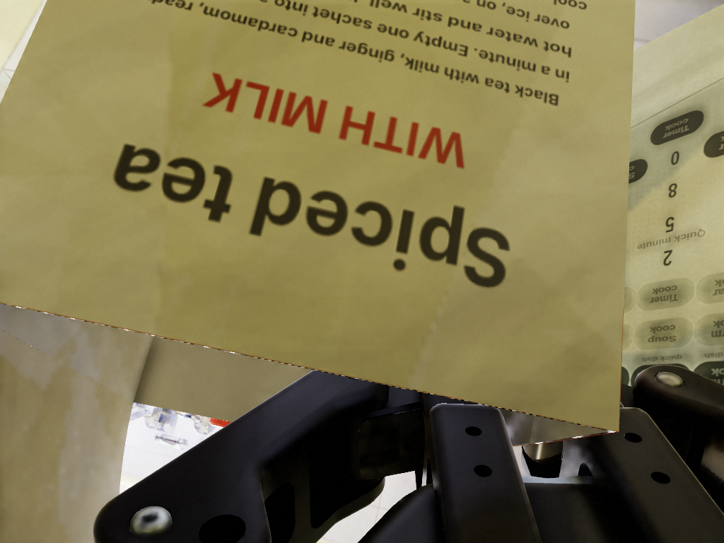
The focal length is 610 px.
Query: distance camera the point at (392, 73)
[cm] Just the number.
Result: 9.8
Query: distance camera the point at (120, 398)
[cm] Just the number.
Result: 18.3
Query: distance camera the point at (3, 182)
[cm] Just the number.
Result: 8.3
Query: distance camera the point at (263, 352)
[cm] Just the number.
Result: 8.1
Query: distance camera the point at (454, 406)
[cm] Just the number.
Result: 9.8
